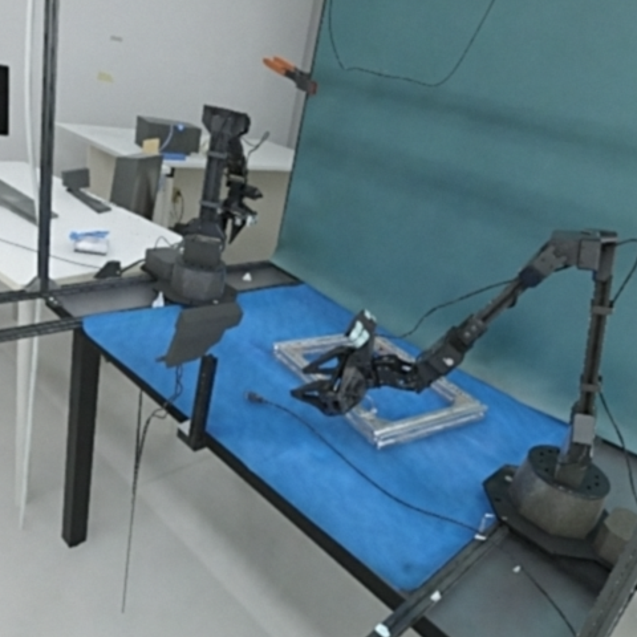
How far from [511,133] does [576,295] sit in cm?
37.6

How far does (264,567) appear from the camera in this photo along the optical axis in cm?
168.9

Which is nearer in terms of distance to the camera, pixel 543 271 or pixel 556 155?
pixel 543 271

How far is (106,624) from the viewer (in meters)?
1.422

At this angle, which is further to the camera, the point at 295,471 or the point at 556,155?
the point at 556,155

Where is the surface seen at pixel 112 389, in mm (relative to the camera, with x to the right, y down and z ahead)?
(-829, 285, 2339)

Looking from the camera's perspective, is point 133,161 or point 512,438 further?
point 133,161

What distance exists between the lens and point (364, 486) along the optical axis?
939mm

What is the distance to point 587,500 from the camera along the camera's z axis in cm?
86.2

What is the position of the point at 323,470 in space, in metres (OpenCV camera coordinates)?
(0.007, 0.246, 0.953)

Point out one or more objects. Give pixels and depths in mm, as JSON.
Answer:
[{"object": "black usb cable", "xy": [258, 398], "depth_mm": 1083}]

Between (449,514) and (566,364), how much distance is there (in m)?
0.533

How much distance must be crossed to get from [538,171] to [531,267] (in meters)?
0.548

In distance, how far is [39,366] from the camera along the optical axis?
2.373m

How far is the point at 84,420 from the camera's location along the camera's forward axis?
144.0 cm

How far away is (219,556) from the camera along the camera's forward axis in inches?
66.45

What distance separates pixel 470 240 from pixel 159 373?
2.529 feet

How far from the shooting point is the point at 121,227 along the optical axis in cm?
193.4
